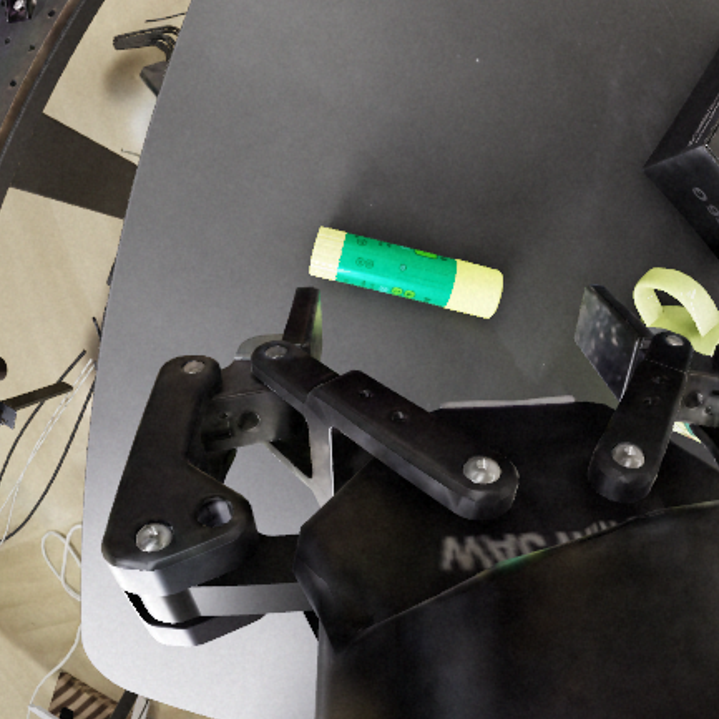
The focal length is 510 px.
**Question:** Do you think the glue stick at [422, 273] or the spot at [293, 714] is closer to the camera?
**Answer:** The glue stick at [422, 273].

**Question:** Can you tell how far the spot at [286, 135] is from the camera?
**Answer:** ~304 mm.

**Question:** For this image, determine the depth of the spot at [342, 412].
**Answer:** ~89 mm.

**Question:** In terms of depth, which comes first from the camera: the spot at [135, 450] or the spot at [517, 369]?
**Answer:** The spot at [135, 450].

